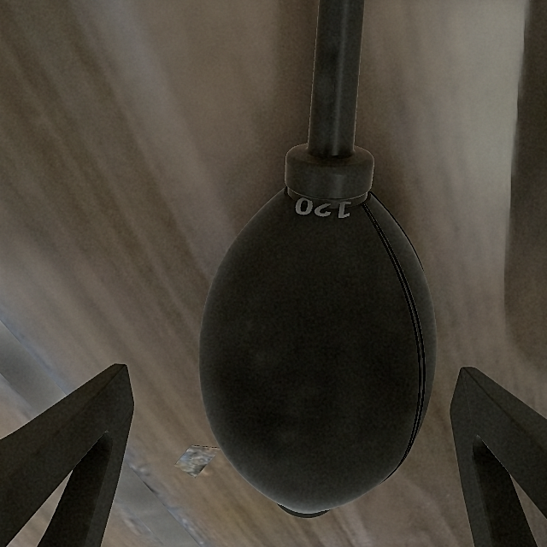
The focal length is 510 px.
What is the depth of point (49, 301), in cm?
14.7
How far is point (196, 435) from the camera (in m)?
0.181
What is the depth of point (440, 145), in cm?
11.4
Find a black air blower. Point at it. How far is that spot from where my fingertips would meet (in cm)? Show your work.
Where the fingertips would meet: pixel (290, 385), depth ≈ 11.6 cm
Black air blower: pixel (332, 338), depth ≈ 8.7 cm
Forward = object depth - fingertip depth = 8.7 - 11.6 = -2.9 cm
Right of the fingertips ≈ 0.6 cm
Down from the fingertips ≈ -1.5 cm
Straight-line distance = √(forward² + right² + down²) = √((-2.9)² + 0.6² + (-1.5)²) = 3.3 cm
